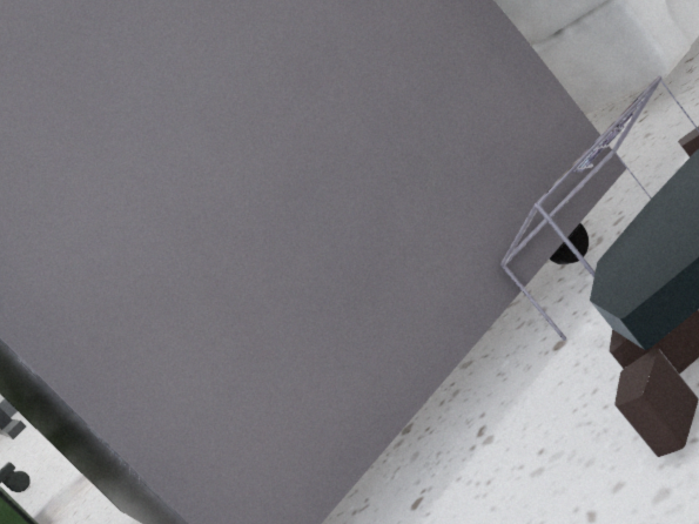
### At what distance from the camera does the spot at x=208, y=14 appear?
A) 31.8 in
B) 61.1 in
A) 31.8 in

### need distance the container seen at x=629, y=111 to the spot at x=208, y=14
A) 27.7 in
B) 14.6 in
B) 14.6 in

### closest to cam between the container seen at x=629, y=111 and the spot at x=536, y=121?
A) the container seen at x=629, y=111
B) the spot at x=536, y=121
A) the container seen at x=629, y=111

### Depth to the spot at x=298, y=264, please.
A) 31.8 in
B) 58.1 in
A) 31.8 in

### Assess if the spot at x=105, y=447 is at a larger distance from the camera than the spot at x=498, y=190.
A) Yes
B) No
B) No

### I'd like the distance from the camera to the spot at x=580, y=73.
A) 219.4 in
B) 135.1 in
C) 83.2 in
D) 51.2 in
D) 51.2 in

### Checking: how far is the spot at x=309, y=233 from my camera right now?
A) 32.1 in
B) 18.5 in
A) 32.1 in

